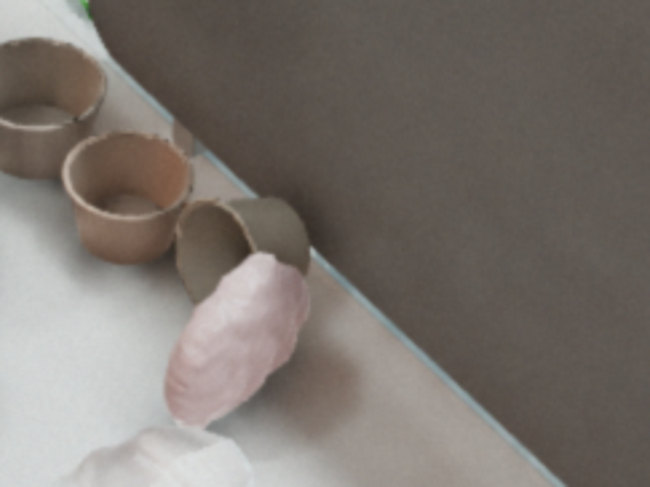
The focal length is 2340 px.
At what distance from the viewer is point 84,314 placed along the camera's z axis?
4.349ft

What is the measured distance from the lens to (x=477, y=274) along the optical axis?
1.23 meters

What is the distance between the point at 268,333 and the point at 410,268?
88 mm

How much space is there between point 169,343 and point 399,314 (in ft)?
0.43

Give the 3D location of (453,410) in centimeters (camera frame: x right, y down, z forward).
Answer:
(7.1, 9.2, 129.8)

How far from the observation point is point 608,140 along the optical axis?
109.1 cm

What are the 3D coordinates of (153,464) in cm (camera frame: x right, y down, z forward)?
(-7.7, 9.9, 105.4)

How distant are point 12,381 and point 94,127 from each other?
0.711ft

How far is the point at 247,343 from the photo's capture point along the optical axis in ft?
4.05

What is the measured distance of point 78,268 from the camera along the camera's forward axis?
4.432ft

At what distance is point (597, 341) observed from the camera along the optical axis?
1163 mm

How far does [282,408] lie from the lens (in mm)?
1288

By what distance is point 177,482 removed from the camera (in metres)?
1.05
